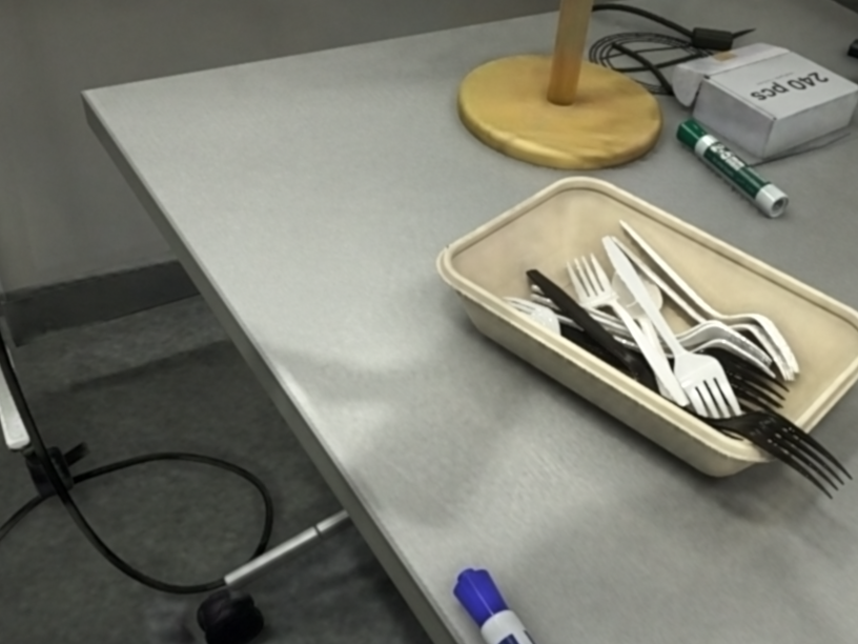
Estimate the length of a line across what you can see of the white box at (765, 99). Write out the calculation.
Actual span ≈ 13.0 cm
Opposite edges: (690, 61), (829, 132)
Span in pixels = √((829 - 690)² + (132 - 61)²) = 156 px
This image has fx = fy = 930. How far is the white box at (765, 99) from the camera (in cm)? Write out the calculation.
Depth = focal length × actual span / span in pixels = 930 × 13.0 / 156 = 77.5 cm
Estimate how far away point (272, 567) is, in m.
1.193
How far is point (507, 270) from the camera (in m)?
0.570
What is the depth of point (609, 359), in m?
0.541
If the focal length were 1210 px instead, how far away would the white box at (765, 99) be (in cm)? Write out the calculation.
Depth = focal length × actual span / span in pixels = 1210 × 13.0 / 156 = 100.8 cm
